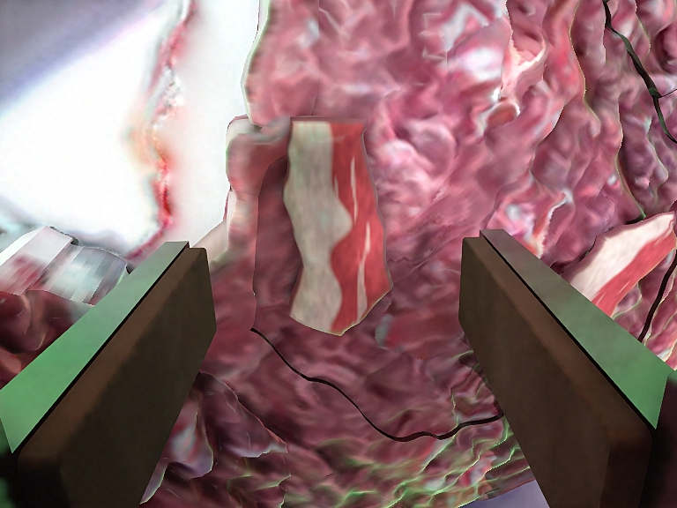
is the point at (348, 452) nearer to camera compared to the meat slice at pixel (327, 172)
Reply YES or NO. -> NO.
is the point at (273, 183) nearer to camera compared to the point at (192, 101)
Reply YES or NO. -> YES.
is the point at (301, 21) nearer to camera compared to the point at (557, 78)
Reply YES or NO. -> YES.
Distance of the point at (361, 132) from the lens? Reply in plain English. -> The point at (361, 132) is at a depth of 109 mm.
